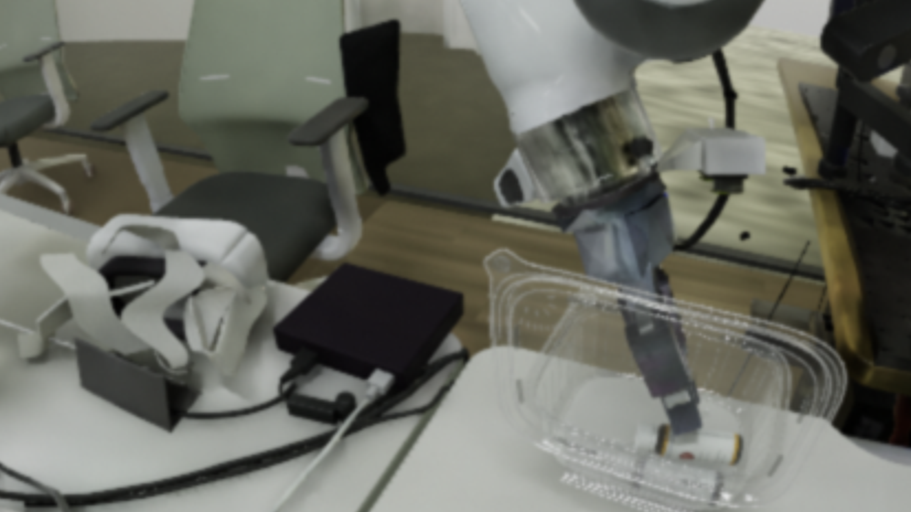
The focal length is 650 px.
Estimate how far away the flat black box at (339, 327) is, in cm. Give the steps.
Physical span: about 14.0 cm
Opposite edges: (284, 317), (441, 346)
Span in pixels = sqrt((441 - 284)^2 + (346 - 317)^2) = 160 px
Depth = focal length * physical span / span in pixels = 650 * 14.0 / 160 = 56.9 cm
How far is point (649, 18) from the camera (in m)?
0.268
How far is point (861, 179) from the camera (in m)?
0.771
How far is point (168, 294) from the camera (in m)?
0.492
